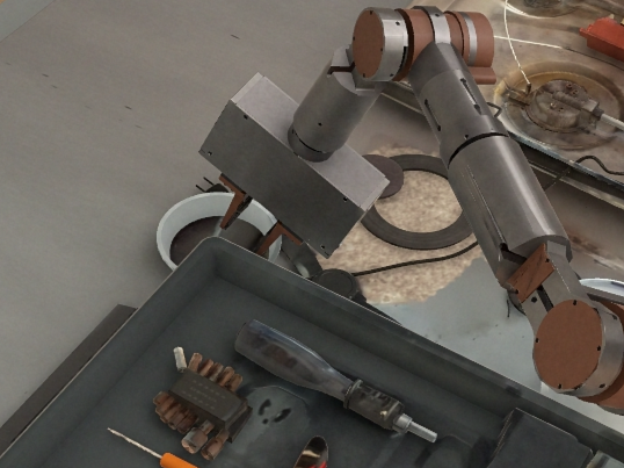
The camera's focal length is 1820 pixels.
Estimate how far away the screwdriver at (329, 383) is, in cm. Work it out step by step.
Actual size ≈ 16.1 cm
Edge pixels: (239, 329), (407, 430)
Size in pixels = √((407 - 239)² + (430 - 329)²) = 196 px
Depth = focal length · actual size / size in pixels = 1820 · 16.1 / 196 = 149.5 cm
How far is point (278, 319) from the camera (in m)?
1.54
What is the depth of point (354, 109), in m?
1.42
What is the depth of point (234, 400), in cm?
144.6
